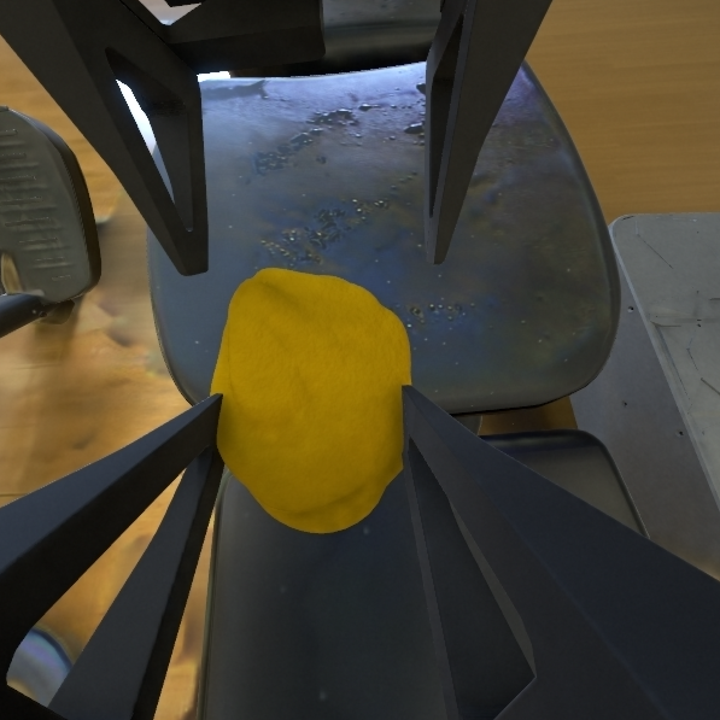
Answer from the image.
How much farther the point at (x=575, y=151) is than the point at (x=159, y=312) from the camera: 5.0 cm.
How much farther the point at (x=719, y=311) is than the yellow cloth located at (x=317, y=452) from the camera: 37.2 cm.
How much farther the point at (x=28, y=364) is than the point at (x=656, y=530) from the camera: 18.4 cm.
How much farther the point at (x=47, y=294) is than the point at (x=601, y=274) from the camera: 36.2 cm.
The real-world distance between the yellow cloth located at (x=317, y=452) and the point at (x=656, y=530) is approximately 58.5 cm.
